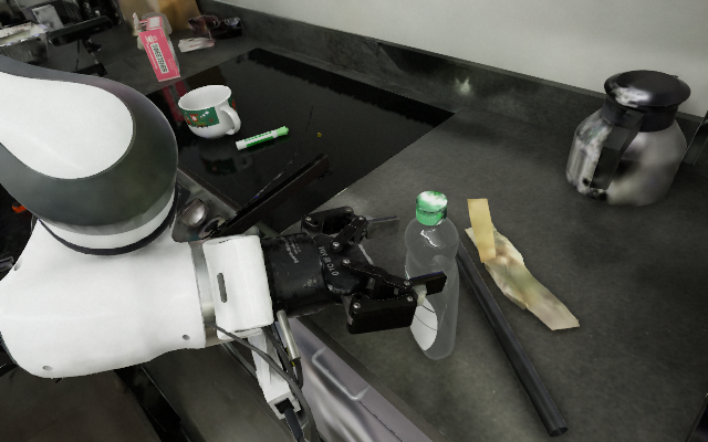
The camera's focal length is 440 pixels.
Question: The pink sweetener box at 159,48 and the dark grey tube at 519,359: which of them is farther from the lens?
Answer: pink sweetener box

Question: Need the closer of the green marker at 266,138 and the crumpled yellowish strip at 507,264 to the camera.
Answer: crumpled yellowish strip

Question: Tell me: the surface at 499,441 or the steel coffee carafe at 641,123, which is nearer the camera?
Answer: surface at 499,441

